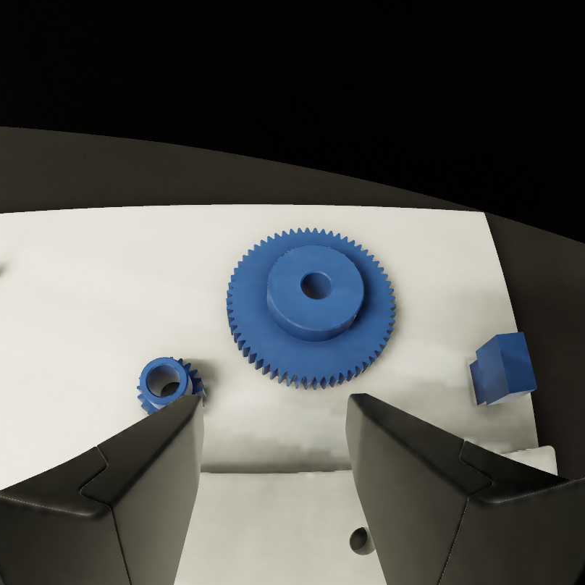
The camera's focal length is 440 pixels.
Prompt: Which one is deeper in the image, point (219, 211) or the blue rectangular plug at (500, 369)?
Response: Point (219, 211).

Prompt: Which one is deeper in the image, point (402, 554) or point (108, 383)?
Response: Point (108, 383).

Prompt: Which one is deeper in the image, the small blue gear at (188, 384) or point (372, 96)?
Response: Point (372, 96).

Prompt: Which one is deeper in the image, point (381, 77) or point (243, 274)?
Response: Point (381, 77).

